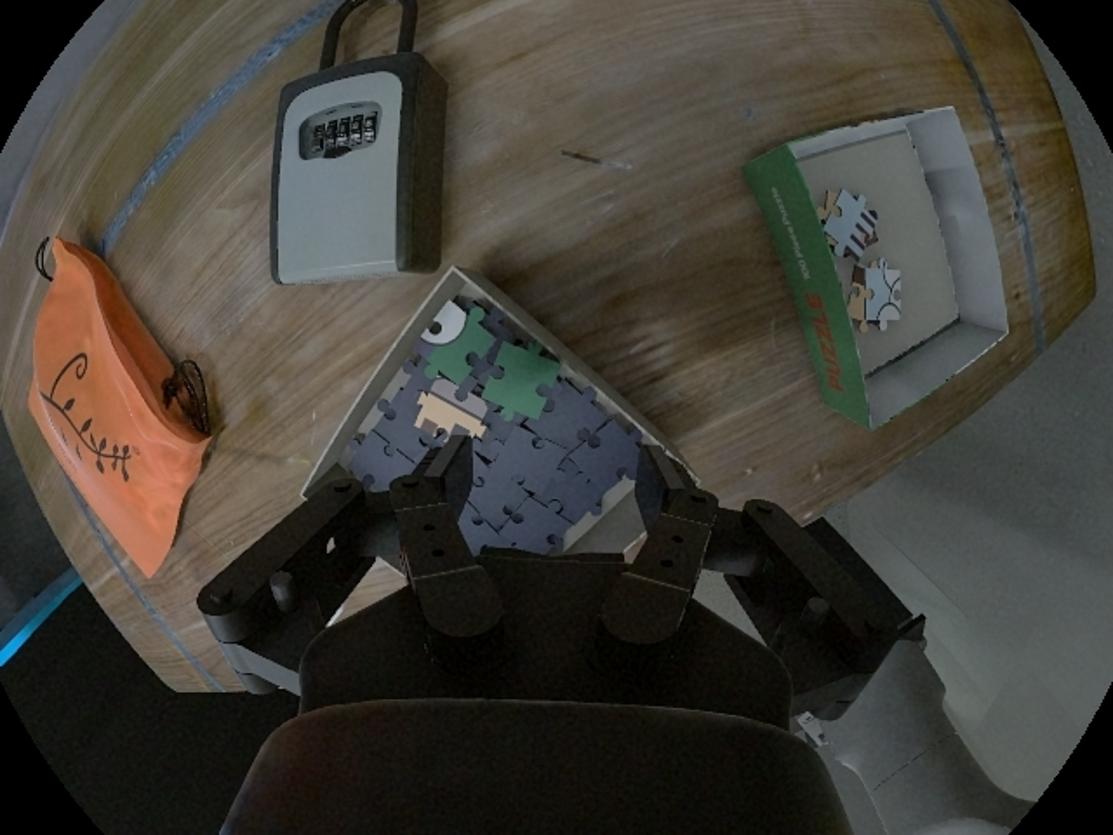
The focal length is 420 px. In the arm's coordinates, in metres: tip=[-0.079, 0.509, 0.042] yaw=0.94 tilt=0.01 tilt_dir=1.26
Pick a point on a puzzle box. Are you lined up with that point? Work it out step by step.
Puzzle box: at (943, 284)
Where the gripper would land: (555, 406)
Error right in the image ≈ 0.270 m
Error up in the image ≈ 0.104 m
Image right, in the arm's axes = (cos(yaw), sin(yaw)) = (cos(0.94), sin(0.94)) = (0.590, 0.808)
Image up, in the arm's axes = (-sin(yaw), cos(yaw)) = (-0.808, 0.590)
Move = error right × image right + error up × image up = 0.270 × (0.590, 0.808) + 0.104 × (-0.808, 0.590) = (0.075, 0.280) m
Target = tip + move = (-0.079, 0.509) + (0.075, 0.280) = (-0.004, 0.789) m
Length of the move = √(0.075² + 0.280²) = 0.290 m
Lined up (within 0.02 m)? 0.290 ≥ 0.02, so no
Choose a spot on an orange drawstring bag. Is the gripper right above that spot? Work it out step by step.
Orange drawstring bag: at (139, 416)
Where the gripper would land: (555, 406)
Error right in the image ≈ -0.291 m
Error up in the image ≈ -0.010 m
Image right, in the arm's axes = (cos(yaw), sin(yaw)) = (cos(0.94), sin(0.94)) = (0.590, 0.808)
Image up, in the arm's axes = (-sin(yaw), cos(yaw)) = (-0.808, 0.590)
Move = error right × image right + error up × image up = -0.291 × (0.590, 0.808) + (-0.010) × (-0.808, 0.590) = (-0.164, -0.241) m
Target = tip + move = (-0.079, 0.509) + (-0.164, -0.241) = (-0.243, 0.268) m
Length of the move = √((-0.164)² + (-0.241)²) = 0.292 m
Lined up (within 0.02 m)? 0.292 ≥ 0.02, so no
